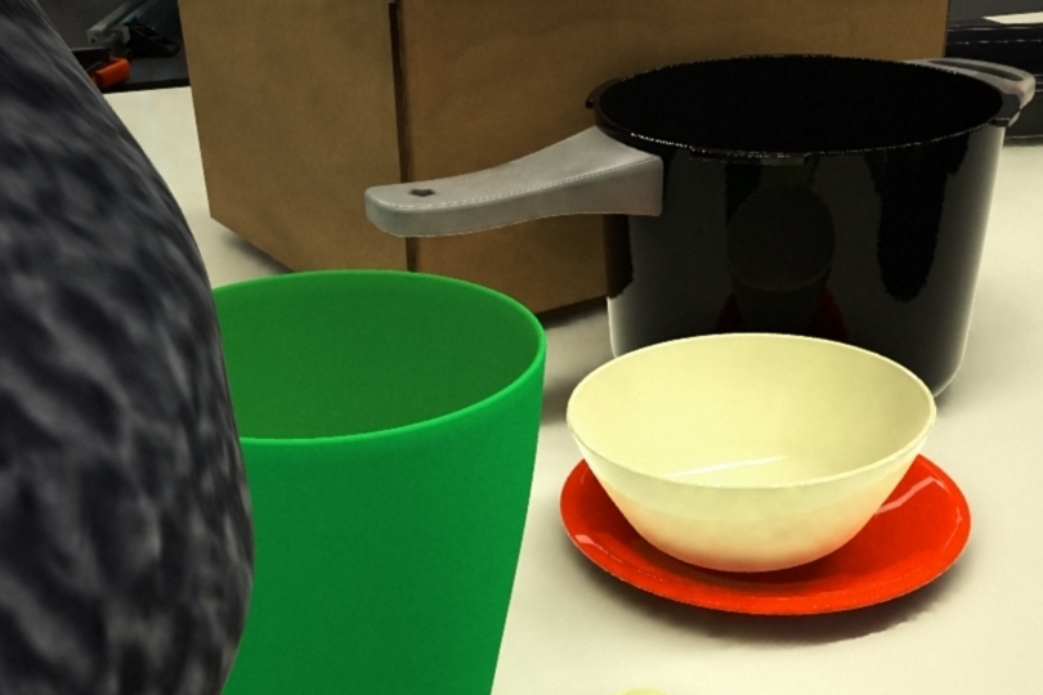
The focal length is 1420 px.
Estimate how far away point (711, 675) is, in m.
0.300
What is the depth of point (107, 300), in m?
0.175
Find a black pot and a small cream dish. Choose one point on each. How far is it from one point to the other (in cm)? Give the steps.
Black pot: pixel (881, 255), depth ≈ 36.8 cm
Small cream dish: pixel (724, 465), depth ≈ 36.1 cm
Gap across the image ≈ 6.8 cm
Depth gap = 36.8 - 36.1 = 0.7 cm
Total distance = sqrt(gap across the image^2 + depth gap^2) = sqrt(6.8^2 + 0.7^2) = 6.8 cm
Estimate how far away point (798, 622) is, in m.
0.317
